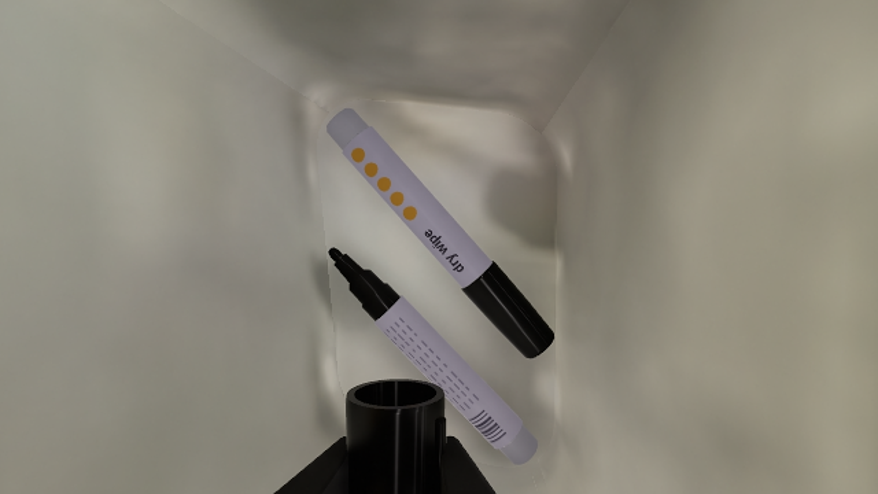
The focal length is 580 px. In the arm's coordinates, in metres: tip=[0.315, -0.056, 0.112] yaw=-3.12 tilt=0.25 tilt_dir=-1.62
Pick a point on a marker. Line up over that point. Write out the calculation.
Marker: at (379, 303)
Going straight down, the gripper lands at: (413, 335)
Offset right in the picture: about -0.014 m
Offset up in the picture: about 0.013 m
Picture right, in the arm's axes = (cos(yaw), sin(yaw)) = (cos(-3.12), sin(-3.12)) = (-1.000, -0.022)
Picture up, in the arm's axes = (-sin(yaw), cos(yaw)) = (0.022, -1.000)
Move = offset right * picture right + offset up * picture up = -0.014 * (-1.000, -0.022) + 0.013 * (0.022, -1.000) = (0.014, -0.013) m
New position = tip + move = (0.315, -0.056) + (0.014, -0.013) = (0.329, -0.069) m
Distance to move = sqrt(0.014^2 + (-0.013)^2) = 0.019 m
Lined up before moving (within 0.02 m)? 0.019 < 0.02, so yes
